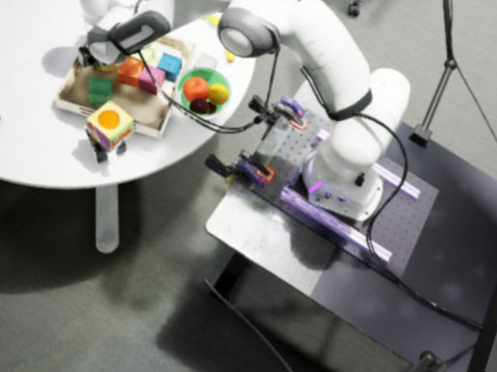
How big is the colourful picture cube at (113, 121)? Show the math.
True span ~ 10.7 cm
Endpoints: (95, 140), (124, 110)
Span in pixels = sqrt((124 - 95)**2 + (140 - 110)**2) = 42 px
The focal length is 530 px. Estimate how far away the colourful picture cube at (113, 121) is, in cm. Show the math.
Depth = focal length * true span / span in pixels = 530 * 10.7 / 42 = 135.0 cm
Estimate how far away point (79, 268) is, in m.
1.920
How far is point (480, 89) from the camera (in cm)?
280.5
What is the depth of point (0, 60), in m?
1.439
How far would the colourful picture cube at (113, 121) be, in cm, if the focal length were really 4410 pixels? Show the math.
Depth = focal length * true span / span in pixels = 4410 * 10.7 / 42 = 1123.5 cm
